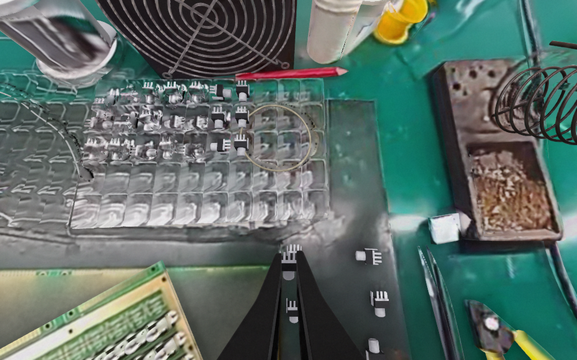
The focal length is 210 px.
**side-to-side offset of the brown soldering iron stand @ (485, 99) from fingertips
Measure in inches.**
6.4 inches right.

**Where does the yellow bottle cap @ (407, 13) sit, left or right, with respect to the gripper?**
Right.

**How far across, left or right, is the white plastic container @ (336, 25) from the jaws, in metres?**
0.036 metres right.

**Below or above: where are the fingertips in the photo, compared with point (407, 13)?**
Below.

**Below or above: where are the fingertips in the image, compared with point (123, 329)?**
Above.

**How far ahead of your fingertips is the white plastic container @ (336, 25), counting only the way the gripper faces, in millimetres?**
121 millimetres.

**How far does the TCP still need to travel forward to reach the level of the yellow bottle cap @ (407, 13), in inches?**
7.4 inches.

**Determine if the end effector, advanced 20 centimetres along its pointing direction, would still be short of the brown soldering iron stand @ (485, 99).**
No.

